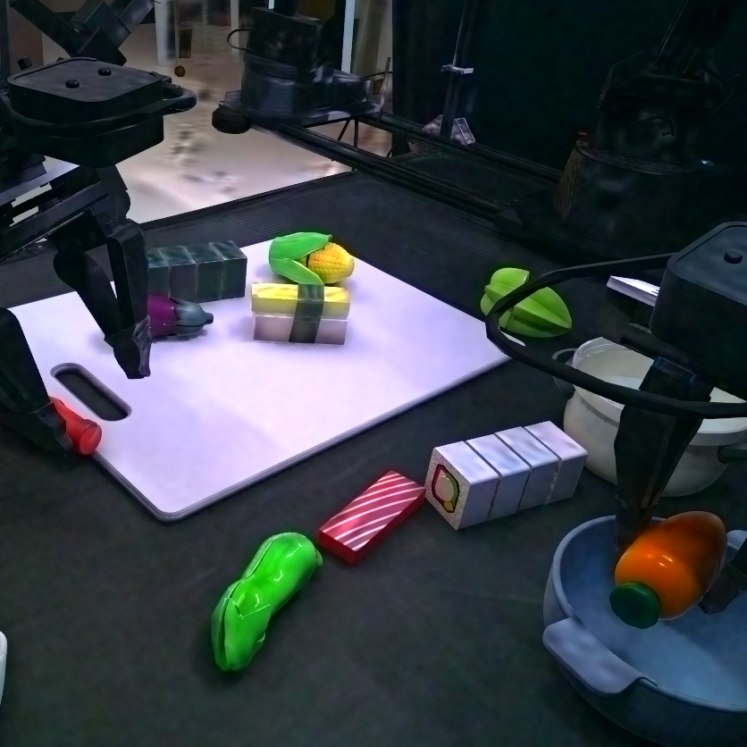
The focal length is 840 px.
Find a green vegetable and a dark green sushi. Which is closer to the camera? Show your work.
Green vegetable: at (276, 574), depth ≈ 41.1 cm
Dark green sushi: at (211, 260), depth ≈ 67.8 cm
Comparison: 41.1 < 67.8
Answer: green vegetable
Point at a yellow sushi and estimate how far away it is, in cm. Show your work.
Pixel: (306, 319)
Endpoints: (252, 311), (348, 315)
Apparent span = √((348 − 252)² + (315 − 311)²) = 96 px
Real span ≈ 7.4 cm
Distance from the camera = focal length × real span / apparent span = 840 × 7.4 / 96 = 64.8 cm
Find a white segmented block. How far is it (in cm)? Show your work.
Pixel: (558, 485)
Endpoints: (550, 421), (571, 497)
Apparent span = √((571 − 550)² + (497 − 421)²) = 79 px
Real span ≈ 4.9 cm
Distance from the camera = focal length × real span / apparent span = 840 × 4.9 / 79 = 52.1 cm
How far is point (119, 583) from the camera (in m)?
0.440
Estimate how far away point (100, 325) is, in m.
0.455
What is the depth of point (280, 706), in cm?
38.5
